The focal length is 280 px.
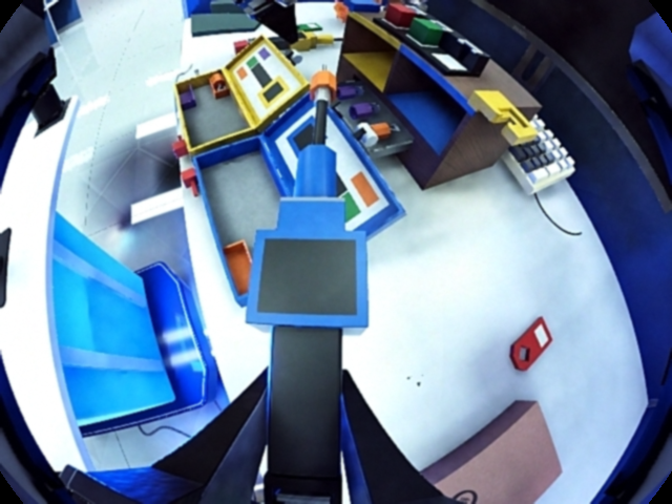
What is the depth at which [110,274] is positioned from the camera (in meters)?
0.545

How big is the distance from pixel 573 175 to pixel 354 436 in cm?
55.7

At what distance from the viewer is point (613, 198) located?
0.293 metres

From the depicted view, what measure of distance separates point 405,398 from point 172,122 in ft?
5.438

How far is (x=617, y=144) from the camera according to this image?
0.254 metres

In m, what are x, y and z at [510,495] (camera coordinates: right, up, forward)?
(0.160, -0.222, 0.145)

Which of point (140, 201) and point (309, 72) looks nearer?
point (309, 72)

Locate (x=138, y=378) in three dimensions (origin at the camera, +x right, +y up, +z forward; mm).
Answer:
(-468, -299, 488)

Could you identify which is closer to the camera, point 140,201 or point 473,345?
point 473,345

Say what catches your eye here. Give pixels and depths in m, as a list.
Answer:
- black rack (453, 60): 0.211 m
- red tag (539, 329): 0.243 m

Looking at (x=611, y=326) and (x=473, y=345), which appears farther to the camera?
(x=611, y=326)

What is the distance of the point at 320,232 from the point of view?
10.3cm

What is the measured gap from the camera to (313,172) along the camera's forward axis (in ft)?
0.391

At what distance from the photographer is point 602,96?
7.10 inches

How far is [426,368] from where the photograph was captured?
221 mm

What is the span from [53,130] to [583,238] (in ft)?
3.014

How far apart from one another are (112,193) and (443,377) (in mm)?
1492

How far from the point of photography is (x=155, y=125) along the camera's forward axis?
122.3cm
